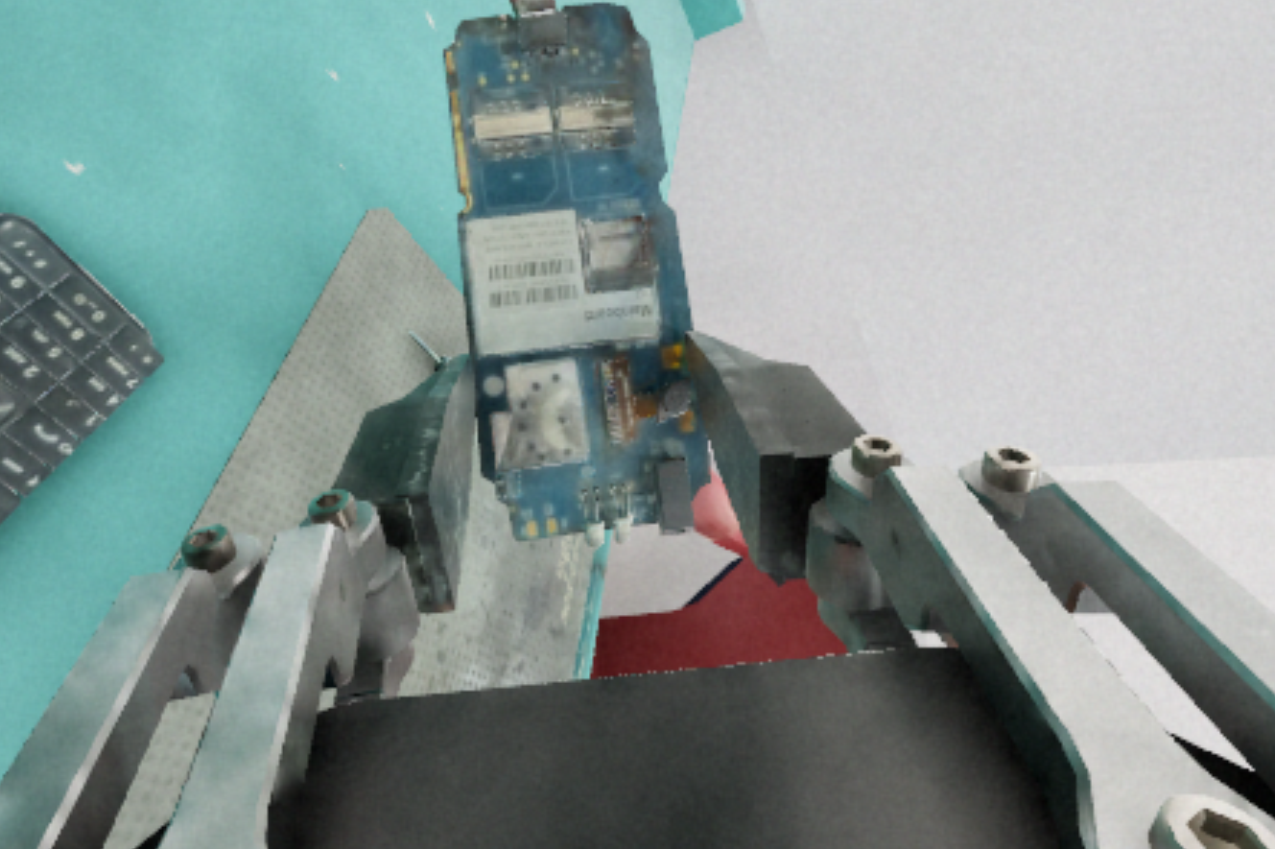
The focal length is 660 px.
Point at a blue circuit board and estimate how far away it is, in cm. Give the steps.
Pixel: (574, 125)
Endpoints: (463, 279), (681, 251)
Size in the image = sqrt((681 - 463)^2 + (279 - 251)^2) = 220 px
Real size: about 4.9 cm
Depth = focal length * real size / size in the image = 660 * 4.9 / 220 = 14.7 cm
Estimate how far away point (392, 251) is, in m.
0.314
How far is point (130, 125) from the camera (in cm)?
21.9
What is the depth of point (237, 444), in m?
0.233
